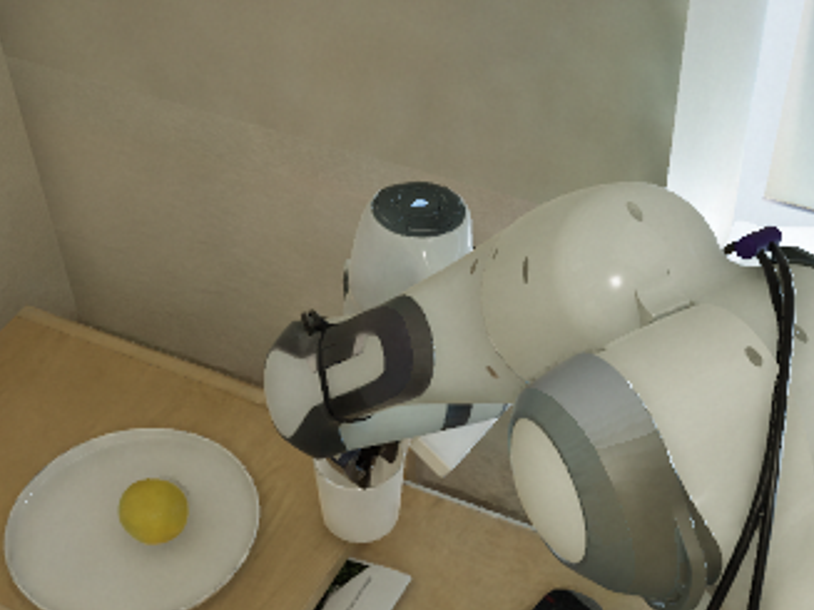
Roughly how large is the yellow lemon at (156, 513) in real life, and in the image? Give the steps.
Real size ≈ 7.1 cm
Opposite edges: (129, 486), (177, 534)
Size in pixels = sqrt((177 - 129)^2 + (534 - 486)^2) = 68 px
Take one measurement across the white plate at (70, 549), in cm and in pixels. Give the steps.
Real size ≈ 27.1 cm
Opposite edges: (4, 529), (258, 529)
Size in pixels = 258 - 4 = 254 px
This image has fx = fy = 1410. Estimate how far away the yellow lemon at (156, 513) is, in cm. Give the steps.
Distance from the camera = focal length * real size / size in pixels = 1410 * 7.1 / 68 = 147.2 cm
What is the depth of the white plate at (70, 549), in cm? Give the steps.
Distance from the camera = focal length * real size / size in pixels = 1410 * 27.1 / 254 = 150.4 cm
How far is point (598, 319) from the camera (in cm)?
67.9
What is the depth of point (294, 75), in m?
1.448
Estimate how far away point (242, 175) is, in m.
1.585
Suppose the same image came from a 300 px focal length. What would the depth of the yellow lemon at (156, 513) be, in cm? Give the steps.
Distance from the camera = focal length * real size / size in pixels = 300 * 7.1 / 68 = 31.3 cm
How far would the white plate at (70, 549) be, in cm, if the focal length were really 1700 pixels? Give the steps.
Distance from the camera = focal length * real size / size in pixels = 1700 * 27.1 / 254 = 181.4 cm
